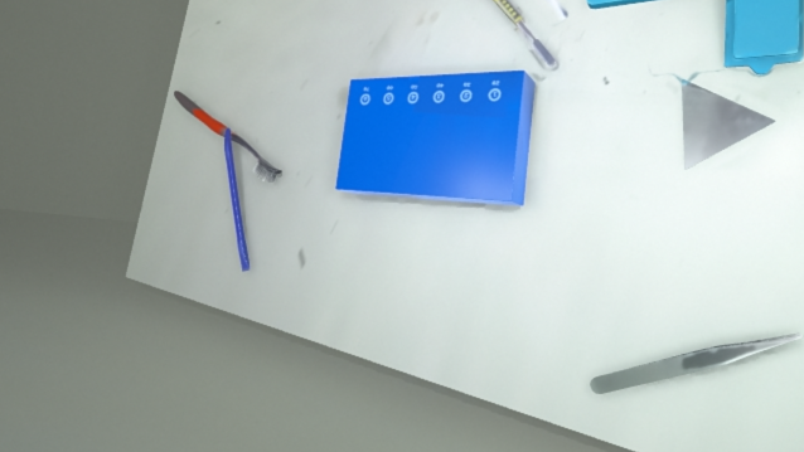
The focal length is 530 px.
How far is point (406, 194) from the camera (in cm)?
40.2
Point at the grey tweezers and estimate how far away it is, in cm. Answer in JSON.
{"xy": [608, 380], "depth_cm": 33.7}
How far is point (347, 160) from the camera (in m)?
0.430
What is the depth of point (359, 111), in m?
0.432
